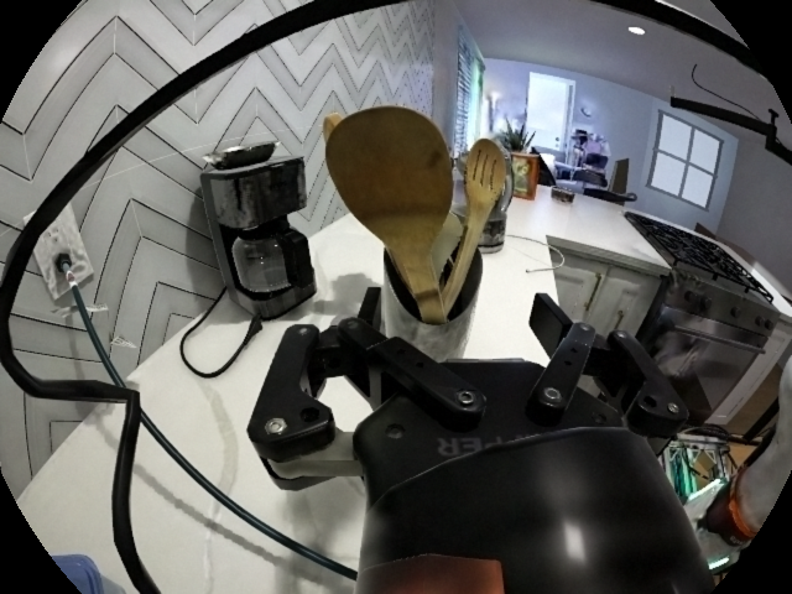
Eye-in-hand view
In the end effector's frame, what's the up/down move from the current aim to the slotted wooden spoon at pixel <480, 201> (inches)?

up by 1.3

What is the projected distance from the fingertips to the glass carafe at pixel <284, 251> along the approach direction (inches)? Number only.

10.2

Is the glass carafe at pixel <284, 251> left or right of the gripper, and by how much (inches)?

left by 8.8

Is the slotted wooden spoon at pixel <480, 201> on the gripper's right or left side?

right

Does the surface at <443, 317> lie closer than 2 inches to the tips of the claw?

no

To aim at the surface at <150, 400>, where should the TCP go, across and up or down (inches)?

left by 15.7, then down by 7.9

Which way is the surface at <291, 173> from the gripper, left or right?

left

